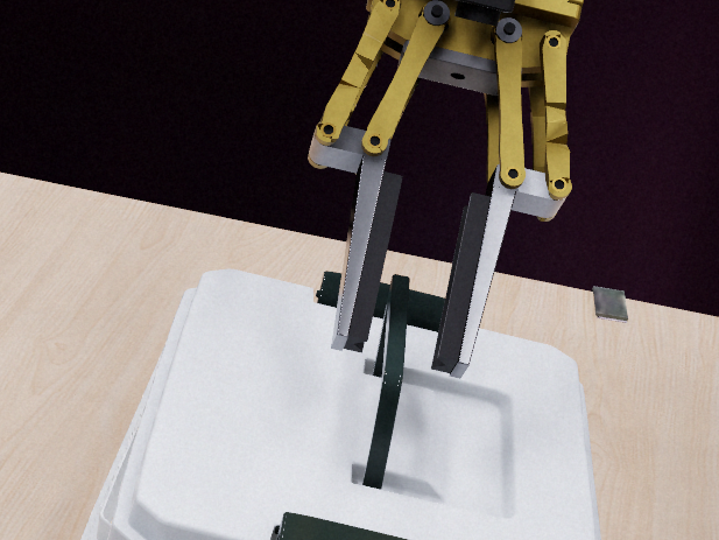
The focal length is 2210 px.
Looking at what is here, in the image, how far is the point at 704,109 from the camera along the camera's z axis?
2308 millimetres

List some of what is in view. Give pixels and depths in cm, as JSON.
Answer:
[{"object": "white box lid", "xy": [303, 457], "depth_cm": 82.3}]

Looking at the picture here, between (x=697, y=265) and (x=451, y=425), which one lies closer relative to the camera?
(x=451, y=425)

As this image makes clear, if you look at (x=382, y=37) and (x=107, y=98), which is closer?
(x=382, y=37)

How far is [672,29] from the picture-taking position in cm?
229.8

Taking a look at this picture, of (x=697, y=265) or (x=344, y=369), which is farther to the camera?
(x=697, y=265)

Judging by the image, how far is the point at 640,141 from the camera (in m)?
2.33

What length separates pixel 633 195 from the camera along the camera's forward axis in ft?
7.71

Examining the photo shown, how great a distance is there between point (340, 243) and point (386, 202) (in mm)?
583

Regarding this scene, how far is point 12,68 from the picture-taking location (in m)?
2.41

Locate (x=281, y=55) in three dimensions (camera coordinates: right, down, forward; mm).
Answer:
(-83, -227, 2347)

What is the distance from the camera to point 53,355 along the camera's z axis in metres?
1.22

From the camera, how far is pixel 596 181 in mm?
2348

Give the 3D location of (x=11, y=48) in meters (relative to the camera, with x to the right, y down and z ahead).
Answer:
(-0.378, -0.240, 2.402)

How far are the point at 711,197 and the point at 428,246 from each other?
12.14 inches

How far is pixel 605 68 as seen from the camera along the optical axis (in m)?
2.31

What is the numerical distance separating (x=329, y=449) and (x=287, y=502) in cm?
4.9

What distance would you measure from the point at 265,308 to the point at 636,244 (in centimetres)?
146.5
